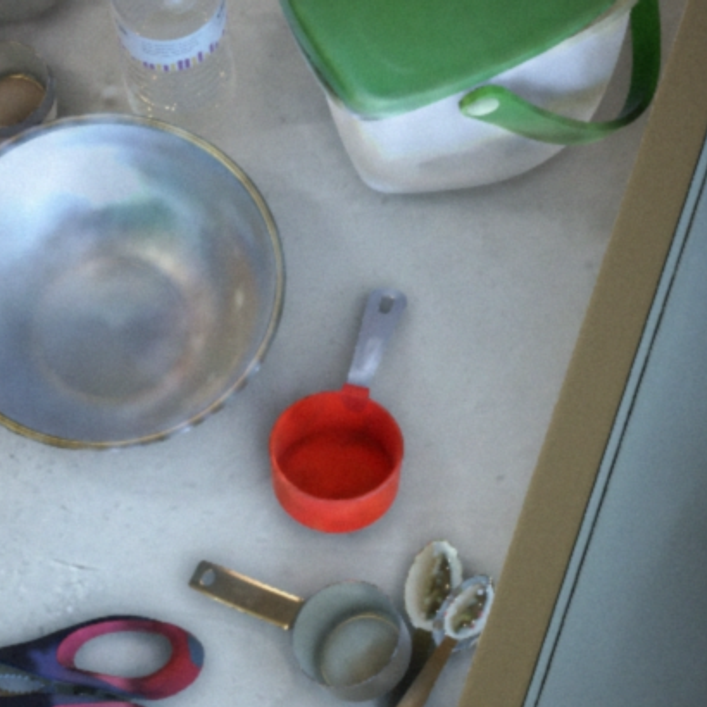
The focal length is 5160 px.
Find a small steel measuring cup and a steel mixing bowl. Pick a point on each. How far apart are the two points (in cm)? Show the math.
Small steel measuring cup: at (345, 663), depth ≈ 277.0 cm
Steel mixing bowl: at (69, 269), depth ≈ 286.1 cm
Difference across the image ≈ 26.1 cm
Depth difference = 286.1 − 277.0 = 9.1 cm
Straight-line distance = √(difference across the image² + depth difference²) = √(26.1² + 9.1²) = 27.6 cm
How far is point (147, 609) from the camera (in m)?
2.791
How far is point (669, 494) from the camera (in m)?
1.618
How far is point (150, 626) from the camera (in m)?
2.769
